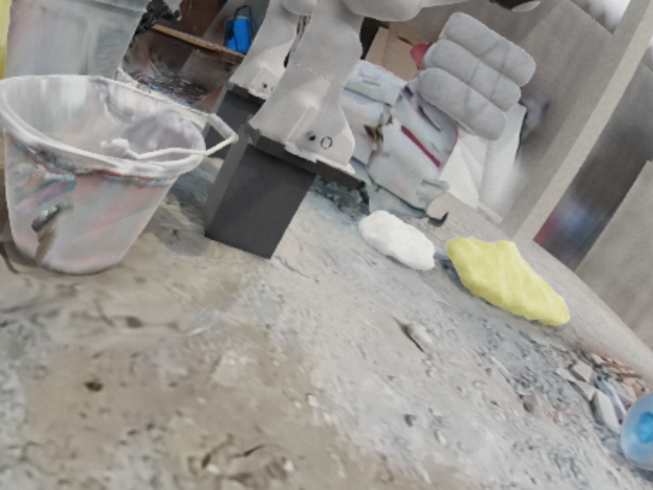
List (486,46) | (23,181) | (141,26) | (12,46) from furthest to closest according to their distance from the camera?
(486,46) → (141,26) → (12,46) → (23,181)

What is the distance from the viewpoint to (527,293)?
1728 millimetres

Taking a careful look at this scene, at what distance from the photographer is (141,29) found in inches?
45.84

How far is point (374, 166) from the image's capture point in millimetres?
1688

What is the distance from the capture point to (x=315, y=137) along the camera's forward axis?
763mm

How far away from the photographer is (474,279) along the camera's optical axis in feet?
5.24

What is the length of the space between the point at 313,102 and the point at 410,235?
37.67 inches

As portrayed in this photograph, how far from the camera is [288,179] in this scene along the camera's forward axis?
2.608 ft

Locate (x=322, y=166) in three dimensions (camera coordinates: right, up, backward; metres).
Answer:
(-0.005, 0.140, -0.784)

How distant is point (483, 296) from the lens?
165.5 cm

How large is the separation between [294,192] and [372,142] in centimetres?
92.9

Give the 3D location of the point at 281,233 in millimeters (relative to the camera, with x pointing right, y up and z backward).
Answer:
(-86, 22, -846)

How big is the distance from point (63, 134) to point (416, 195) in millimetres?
1340

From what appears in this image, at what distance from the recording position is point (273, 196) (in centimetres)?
80.3

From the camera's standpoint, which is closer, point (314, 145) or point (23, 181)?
point (23, 181)

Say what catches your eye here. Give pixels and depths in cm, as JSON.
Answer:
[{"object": "small whitish bucket", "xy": [102, 171], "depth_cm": 40.5}, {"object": "crumpled yellow sack", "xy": [476, 263], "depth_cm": 164.6}]

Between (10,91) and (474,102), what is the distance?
4.994 ft

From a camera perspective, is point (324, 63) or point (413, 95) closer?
point (324, 63)
